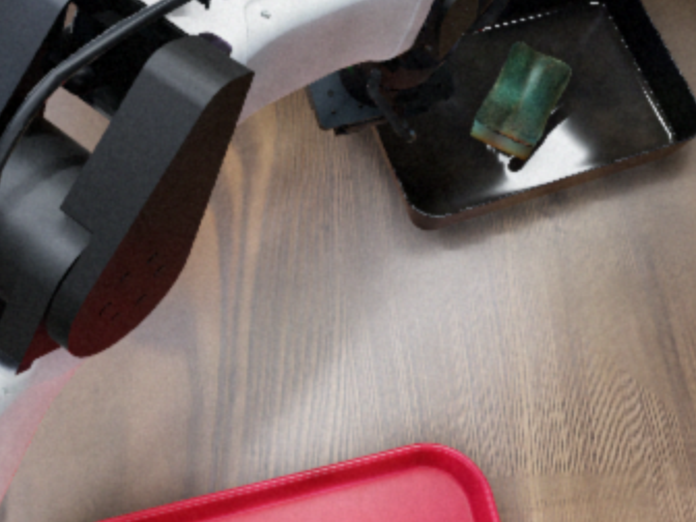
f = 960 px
Pixel (390, 100) is at a depth of 64.4 centimetres.
Pixel (322, 158) is at a depth of 77.6 centimetres.
Pixel (578, 351) is at a depth of 72.5 centimetres.
Pixel (137, 346) is at a depth of 71.0 centimetres.
Pixel (11, 504) is at a depth of 66.6 centimetres.
Pixel (344, 251) is at a depth of 74.6 centimetres.
From where the picture was taken, pixel (226, 340) is about 71.5 centimetres away.
The direct distance between pixel (390, 100) and pixel (137, 346) works out to 25.4 centimetres.
